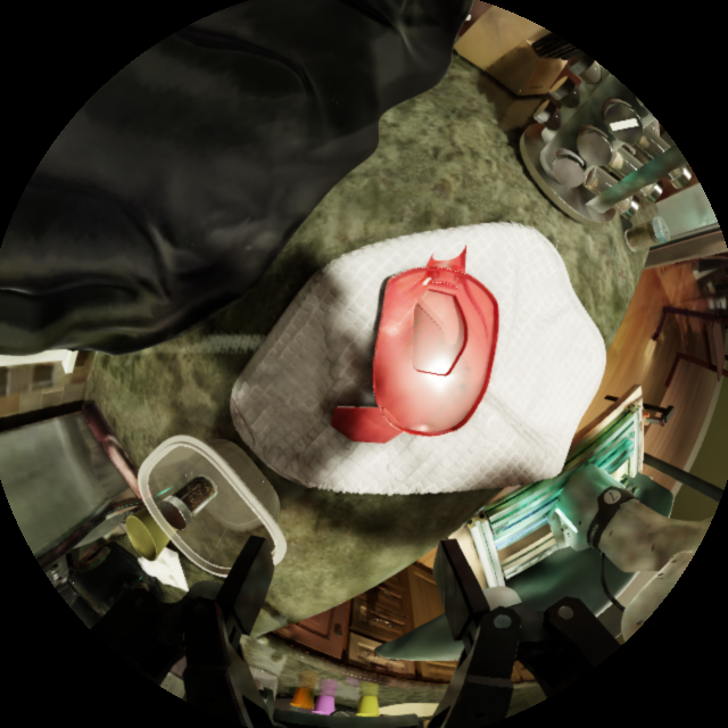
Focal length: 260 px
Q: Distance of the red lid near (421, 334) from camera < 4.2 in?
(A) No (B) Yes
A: (A)
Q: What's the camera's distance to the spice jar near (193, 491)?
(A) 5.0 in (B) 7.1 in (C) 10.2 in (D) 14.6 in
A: (C)
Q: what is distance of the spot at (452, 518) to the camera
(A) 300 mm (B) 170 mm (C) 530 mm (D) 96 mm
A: (A)
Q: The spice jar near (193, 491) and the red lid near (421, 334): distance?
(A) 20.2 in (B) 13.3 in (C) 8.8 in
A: (B)
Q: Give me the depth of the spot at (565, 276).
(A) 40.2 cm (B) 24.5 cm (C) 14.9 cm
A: (B)
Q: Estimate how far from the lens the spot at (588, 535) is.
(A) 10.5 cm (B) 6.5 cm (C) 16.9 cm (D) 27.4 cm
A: (D)
